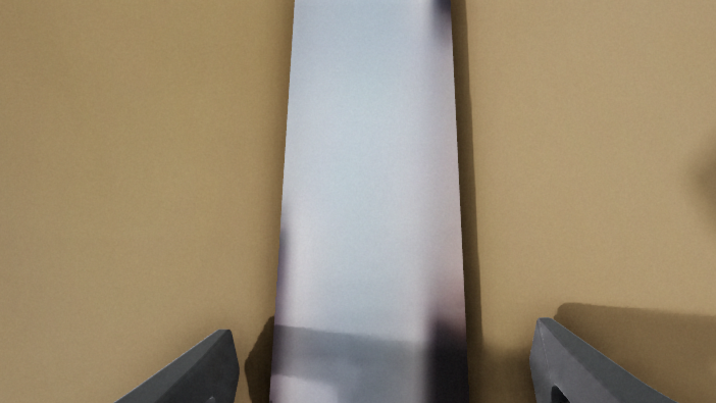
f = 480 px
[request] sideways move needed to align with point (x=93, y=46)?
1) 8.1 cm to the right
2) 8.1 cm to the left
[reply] 2
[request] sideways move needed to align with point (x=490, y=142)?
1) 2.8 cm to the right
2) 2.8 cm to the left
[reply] 1
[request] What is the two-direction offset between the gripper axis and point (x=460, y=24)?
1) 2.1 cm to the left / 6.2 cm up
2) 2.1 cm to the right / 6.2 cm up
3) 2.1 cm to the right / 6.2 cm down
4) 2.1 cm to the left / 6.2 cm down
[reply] 2
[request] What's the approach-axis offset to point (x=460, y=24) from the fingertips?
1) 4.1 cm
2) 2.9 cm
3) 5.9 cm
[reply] 3
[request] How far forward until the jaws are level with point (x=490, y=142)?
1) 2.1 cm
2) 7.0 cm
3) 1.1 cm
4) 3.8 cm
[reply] 4
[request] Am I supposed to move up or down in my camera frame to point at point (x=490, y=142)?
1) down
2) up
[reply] 2
